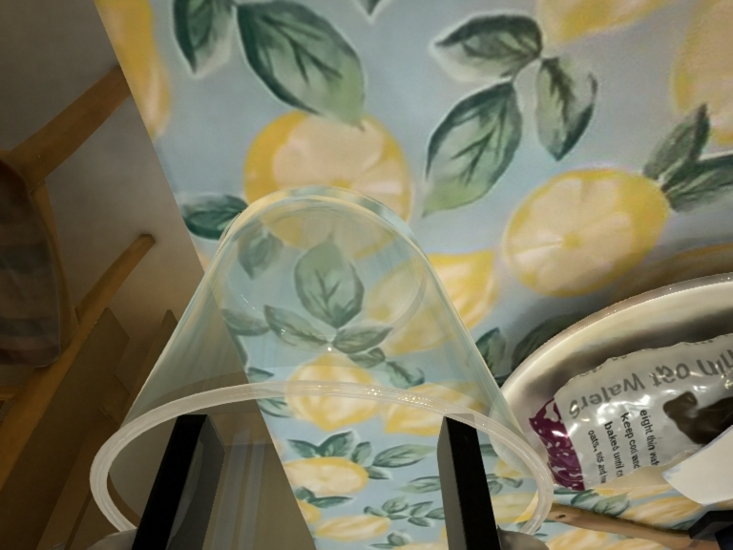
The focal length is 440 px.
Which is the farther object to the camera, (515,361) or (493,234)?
(515,361)

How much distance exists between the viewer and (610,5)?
0.149m

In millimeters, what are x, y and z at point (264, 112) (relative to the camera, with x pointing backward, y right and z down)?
(-173, -40, -64)

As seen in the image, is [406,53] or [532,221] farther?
[532,221]

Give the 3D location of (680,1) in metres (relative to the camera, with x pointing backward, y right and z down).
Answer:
(-0.148, 0.107, -0.093)

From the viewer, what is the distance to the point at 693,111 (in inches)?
6.80

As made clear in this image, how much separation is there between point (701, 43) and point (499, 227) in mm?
98

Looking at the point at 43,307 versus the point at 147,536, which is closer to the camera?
the point at 147,536

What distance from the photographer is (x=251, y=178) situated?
0.192m

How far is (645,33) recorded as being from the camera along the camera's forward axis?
0.509 feet

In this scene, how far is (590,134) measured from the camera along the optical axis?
0.179 m

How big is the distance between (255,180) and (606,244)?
0.171 metres

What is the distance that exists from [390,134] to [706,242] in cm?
16.6

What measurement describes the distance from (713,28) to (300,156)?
0.518 feet

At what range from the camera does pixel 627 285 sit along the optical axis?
0.766 ft

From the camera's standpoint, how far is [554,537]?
48.8 cm

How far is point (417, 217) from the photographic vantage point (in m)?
0.206

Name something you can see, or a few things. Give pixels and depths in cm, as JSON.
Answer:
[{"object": "chair", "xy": [32, 276], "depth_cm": 63.2}]
